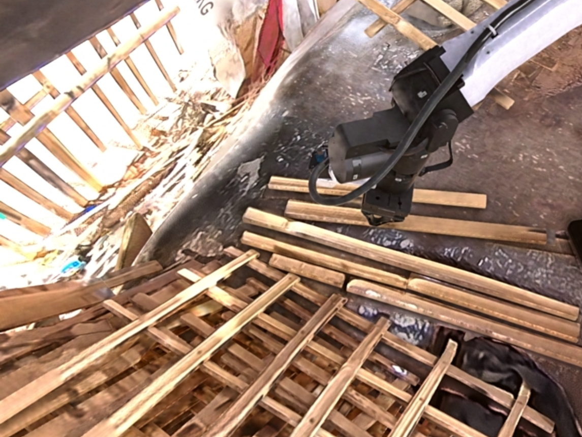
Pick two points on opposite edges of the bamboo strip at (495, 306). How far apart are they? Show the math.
True span ≈ 24.3 cm
Opposite edges: (408, 278), (579, 334)
Apparent span = sqrt((579 - 408)^2 + (334 - 278)^2) = 180 px
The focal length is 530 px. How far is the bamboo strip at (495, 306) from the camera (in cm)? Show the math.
Depth = focal length * true span / apparent span = 530 * 24.3 / 180 = 71.5 cm
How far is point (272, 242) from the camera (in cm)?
85.0
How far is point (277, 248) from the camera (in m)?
0.844
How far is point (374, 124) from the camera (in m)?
0.603
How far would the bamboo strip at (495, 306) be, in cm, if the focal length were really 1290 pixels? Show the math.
Depth = focal length * true span / apparent span = 1290 * 24.3 / 180 = 174.2 cm
